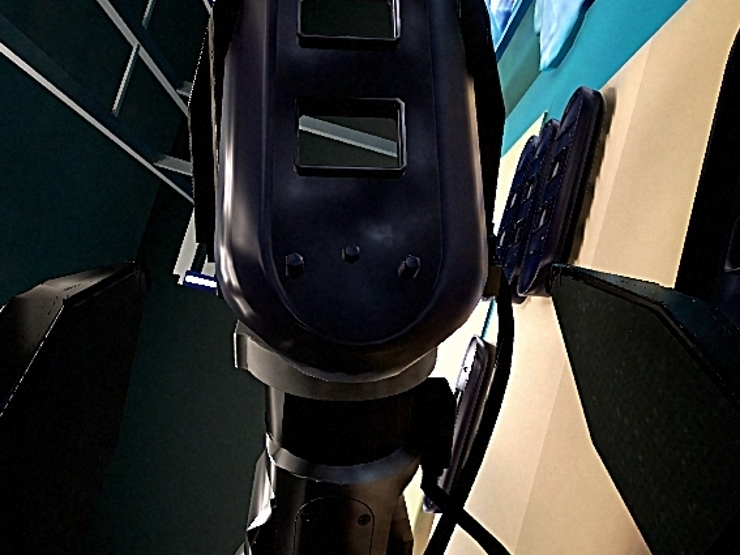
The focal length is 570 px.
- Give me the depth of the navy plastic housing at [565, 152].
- 39.5 cm
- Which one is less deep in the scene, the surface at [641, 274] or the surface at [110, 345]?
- the surface at [110, 345]
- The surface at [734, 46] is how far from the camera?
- 21.6 cm
